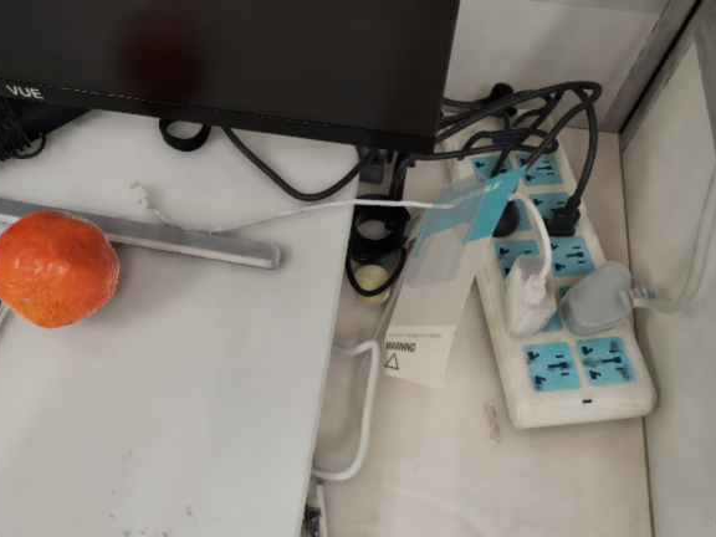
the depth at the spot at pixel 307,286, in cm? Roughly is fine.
Looks like 42cm.
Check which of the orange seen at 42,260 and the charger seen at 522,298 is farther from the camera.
I'd go with the charger.
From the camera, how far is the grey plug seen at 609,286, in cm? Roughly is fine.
43cm from the camera.
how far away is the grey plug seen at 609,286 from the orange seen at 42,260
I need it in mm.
approx 377mm
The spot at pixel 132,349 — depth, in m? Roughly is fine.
Maybe 0.39m.
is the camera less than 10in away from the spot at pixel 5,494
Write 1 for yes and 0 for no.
0
